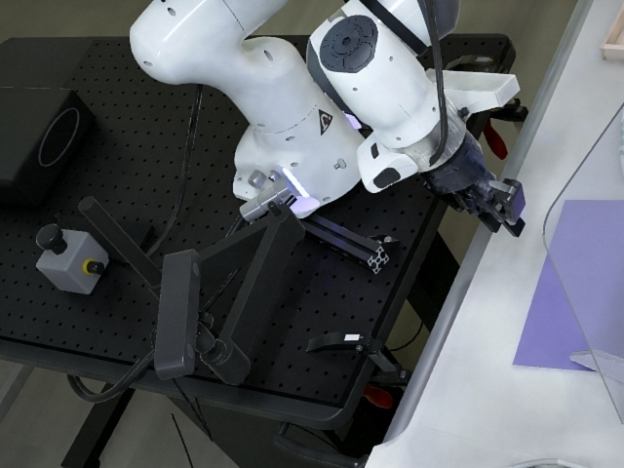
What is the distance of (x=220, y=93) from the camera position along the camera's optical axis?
7.042 ft

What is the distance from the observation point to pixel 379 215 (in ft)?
5.899

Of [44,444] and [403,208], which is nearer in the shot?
[403,208]

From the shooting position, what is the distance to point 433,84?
4.469ft

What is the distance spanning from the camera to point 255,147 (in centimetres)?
178.9

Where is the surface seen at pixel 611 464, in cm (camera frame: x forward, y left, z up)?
(143.8, -34.3, -26.4)

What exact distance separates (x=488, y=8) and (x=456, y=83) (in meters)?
1.775

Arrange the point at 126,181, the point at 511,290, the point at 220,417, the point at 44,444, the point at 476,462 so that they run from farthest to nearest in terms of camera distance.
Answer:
the point at 44,444
the point at 220,417
the point at 126,181
the point at 511,290
the point at 476,462

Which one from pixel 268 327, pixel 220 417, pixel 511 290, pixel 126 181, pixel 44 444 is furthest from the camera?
pixel 44 444

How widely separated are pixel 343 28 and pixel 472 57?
59.9 cm

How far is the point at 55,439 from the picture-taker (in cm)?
290.9

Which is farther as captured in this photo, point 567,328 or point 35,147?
point 35,147

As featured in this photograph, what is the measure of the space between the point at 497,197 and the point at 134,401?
1.631 m

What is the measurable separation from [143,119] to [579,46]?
2.535ft

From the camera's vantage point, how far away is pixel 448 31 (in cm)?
139.3

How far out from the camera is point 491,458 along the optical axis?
1.513 m

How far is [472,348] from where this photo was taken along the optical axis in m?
1.624

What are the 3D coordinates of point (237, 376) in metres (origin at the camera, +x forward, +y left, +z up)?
(1.533, 0.091, -0.174)

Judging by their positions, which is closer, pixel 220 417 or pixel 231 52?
pixel 231 52

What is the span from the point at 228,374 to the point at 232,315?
0.075 meters

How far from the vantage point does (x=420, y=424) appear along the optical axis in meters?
1.588

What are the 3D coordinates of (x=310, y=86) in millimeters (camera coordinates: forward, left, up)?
(1709, 2, 201)

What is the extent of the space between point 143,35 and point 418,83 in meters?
0.419
